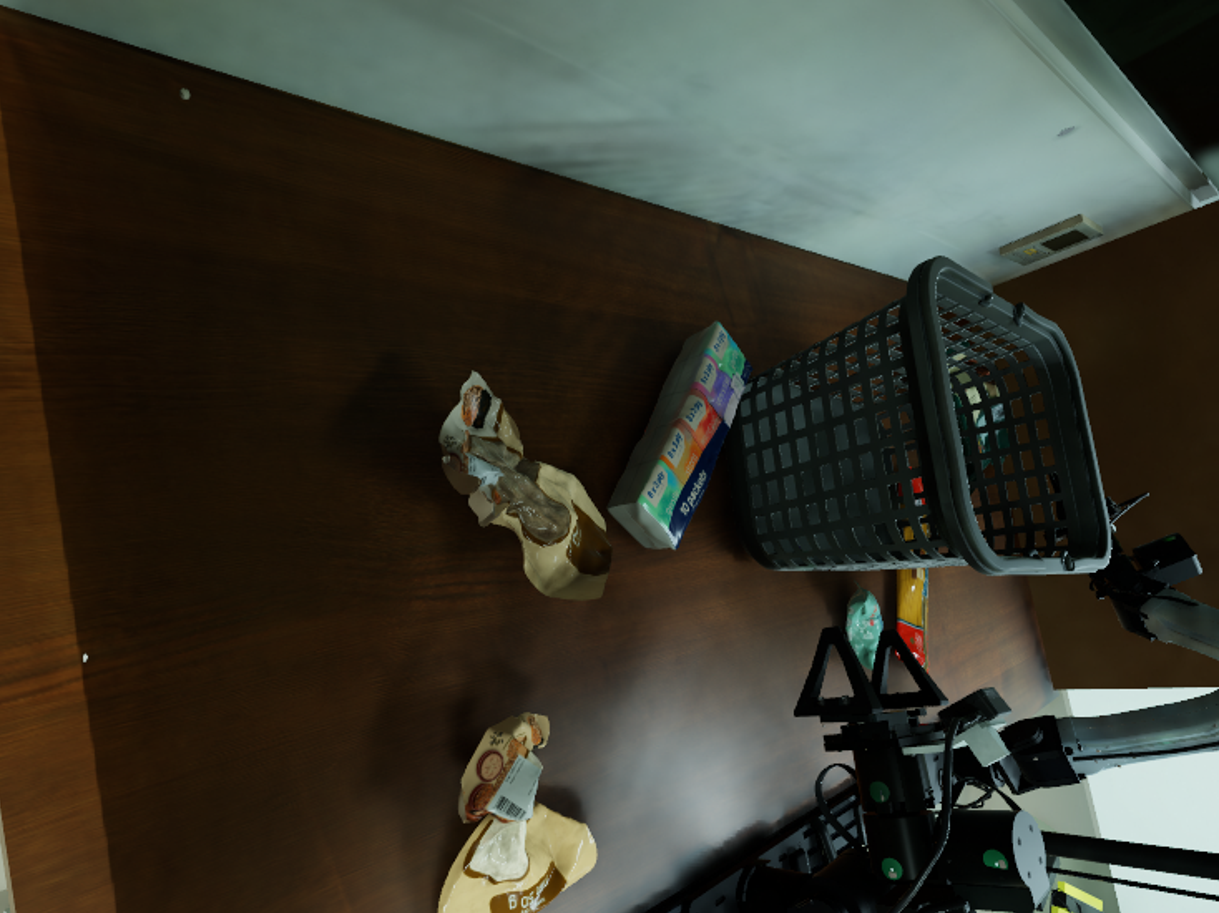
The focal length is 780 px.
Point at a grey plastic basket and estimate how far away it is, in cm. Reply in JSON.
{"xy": [842, 497], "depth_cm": 77.2}
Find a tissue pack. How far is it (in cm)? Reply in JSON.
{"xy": [716, 362], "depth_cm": 84.2}
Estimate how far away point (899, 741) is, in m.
0.626
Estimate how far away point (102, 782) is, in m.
0.458
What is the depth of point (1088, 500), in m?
0.946
